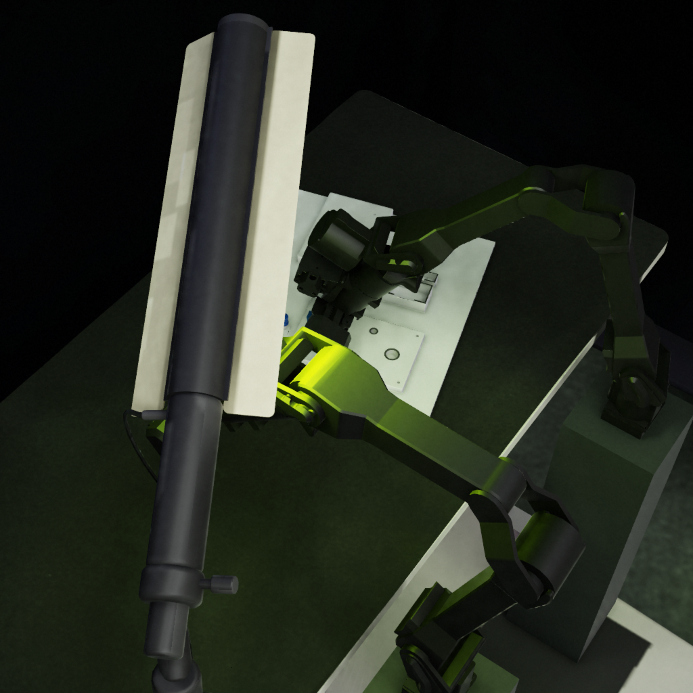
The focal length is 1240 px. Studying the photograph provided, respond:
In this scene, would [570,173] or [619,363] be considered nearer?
[570,173]

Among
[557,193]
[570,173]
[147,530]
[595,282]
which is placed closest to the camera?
[570,173]

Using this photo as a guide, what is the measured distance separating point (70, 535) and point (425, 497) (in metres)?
0.455

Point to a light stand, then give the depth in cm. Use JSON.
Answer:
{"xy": [227, 218], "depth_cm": 104.4}

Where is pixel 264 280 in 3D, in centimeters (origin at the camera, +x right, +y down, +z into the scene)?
(-6.9, -5.6, 105.1)

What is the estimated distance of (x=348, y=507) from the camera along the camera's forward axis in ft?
5.262

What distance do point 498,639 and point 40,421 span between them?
0.897 m

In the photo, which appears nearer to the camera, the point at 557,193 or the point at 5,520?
the point at 5,520

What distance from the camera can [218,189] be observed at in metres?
1.051

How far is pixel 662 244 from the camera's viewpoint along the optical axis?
1936 millimetres

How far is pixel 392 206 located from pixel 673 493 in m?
1.092

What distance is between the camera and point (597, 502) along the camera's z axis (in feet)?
5.812

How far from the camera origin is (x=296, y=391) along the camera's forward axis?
113.7 centimetres

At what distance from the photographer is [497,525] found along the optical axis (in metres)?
1.099

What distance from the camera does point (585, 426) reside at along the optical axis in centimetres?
170.6

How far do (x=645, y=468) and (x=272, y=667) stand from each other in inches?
22.47

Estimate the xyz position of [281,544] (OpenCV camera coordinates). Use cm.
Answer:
(-8.1, 25.0, 156.4)

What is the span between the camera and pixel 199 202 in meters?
1.054
